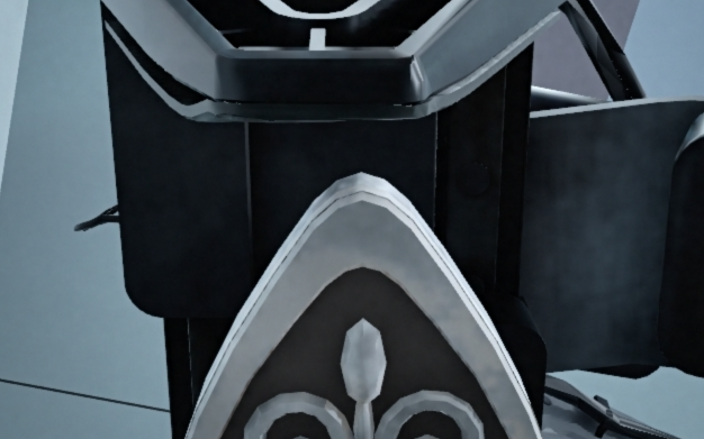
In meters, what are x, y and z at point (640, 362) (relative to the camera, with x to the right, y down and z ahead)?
(0.057, 0.028, 0.184)

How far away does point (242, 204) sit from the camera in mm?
145

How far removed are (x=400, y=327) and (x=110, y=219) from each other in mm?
144

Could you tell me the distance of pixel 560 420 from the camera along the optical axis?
288 mm

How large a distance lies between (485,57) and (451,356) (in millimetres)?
28

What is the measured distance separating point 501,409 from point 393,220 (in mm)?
17

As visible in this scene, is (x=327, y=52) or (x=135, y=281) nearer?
(x=327, y=52)

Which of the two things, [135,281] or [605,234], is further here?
[605,234]

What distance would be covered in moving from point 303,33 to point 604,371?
21.2cm

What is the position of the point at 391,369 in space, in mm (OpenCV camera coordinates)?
(3, 11, 70)

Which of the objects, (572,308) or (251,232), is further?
(572,308)

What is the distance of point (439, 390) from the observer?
70 millimetres

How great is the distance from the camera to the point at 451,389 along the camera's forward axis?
0.07 m

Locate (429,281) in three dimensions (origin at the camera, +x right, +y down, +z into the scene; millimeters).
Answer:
(5, 4, 67)

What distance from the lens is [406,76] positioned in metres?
0.06

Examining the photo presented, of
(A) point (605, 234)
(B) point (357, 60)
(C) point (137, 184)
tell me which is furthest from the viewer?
(A) point (605, 234)

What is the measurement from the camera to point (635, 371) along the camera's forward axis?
0.859 ft

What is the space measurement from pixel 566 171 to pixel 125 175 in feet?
0.26

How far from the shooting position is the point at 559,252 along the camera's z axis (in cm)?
17.8

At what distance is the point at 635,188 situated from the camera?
0.17 metres

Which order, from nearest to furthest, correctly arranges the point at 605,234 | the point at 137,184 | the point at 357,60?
the point at 357,60 < the point at 137,184 < the point at 605,234

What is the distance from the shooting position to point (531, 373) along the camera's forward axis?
0.15m
